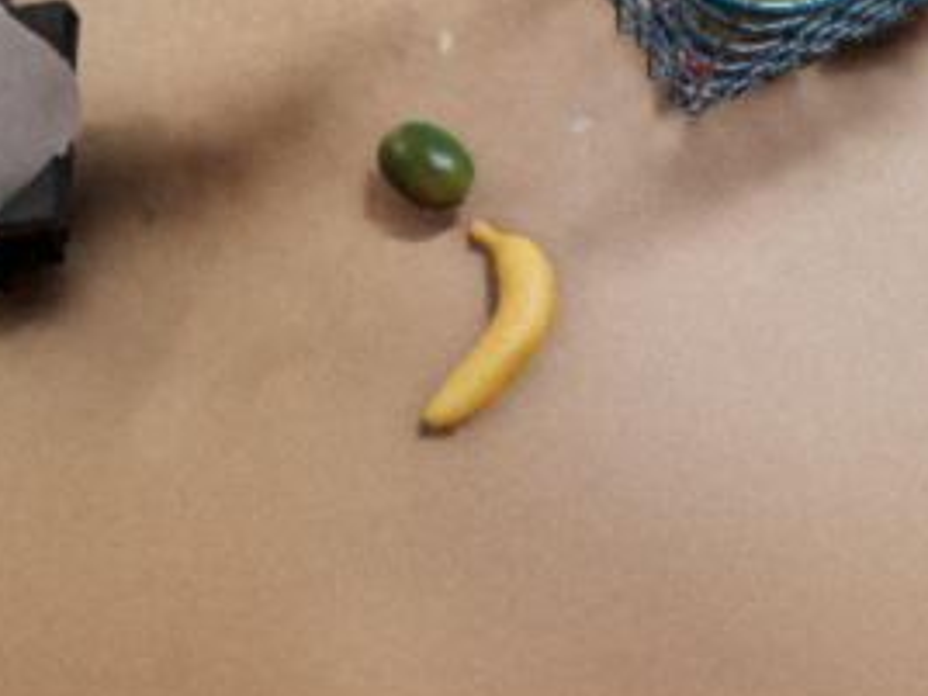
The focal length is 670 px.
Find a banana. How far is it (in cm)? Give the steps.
Pixel: (507, 358)
Edge pixels: (474, 415), (519, 239)
Size in the image = √((519 - 474)² + (415 - 239)²) = 182 px
True size ≈ 13.1 cm
Distance = focal length × true size / size in the image = 670 × 13.1 / 182 = 48.2 cm
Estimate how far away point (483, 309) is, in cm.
50.3
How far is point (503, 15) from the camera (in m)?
0.561
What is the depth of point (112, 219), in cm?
55.3
